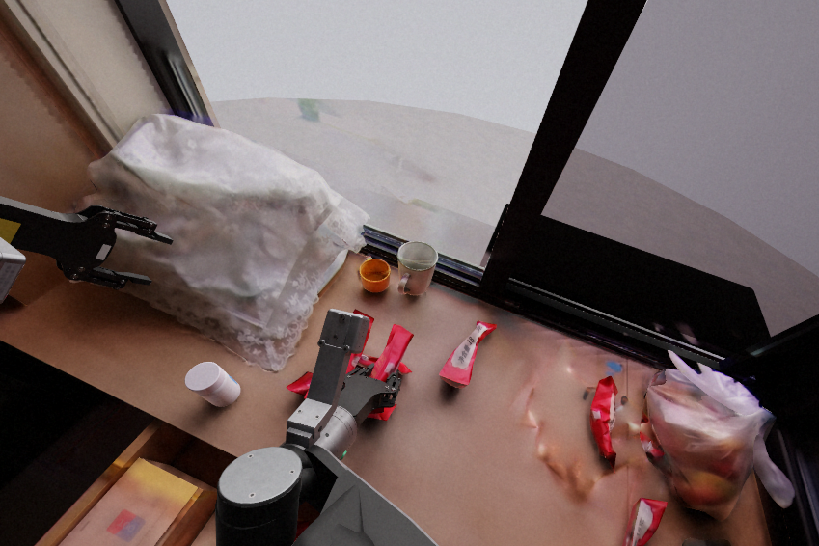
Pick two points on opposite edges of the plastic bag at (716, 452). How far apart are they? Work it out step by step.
Actual size ≈ 22.2 cm
Edge pixels: (693, 509), (744, 385)
Size in pixels = √((744 - 693)² + (509 - 385)²) = 134 px
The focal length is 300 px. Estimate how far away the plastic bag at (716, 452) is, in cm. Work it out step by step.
Depth = focal length · actual size / size in pixels = 300 · 22.2 / 134 = 49.7 cm
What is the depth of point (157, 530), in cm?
44.1
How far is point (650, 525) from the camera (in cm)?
46.2
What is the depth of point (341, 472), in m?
0.27
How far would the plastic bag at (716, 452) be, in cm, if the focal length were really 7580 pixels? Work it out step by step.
Depth = focal length · actual size / size in pixels = 7580 · 22.2 / 134 = 1255.8 cm
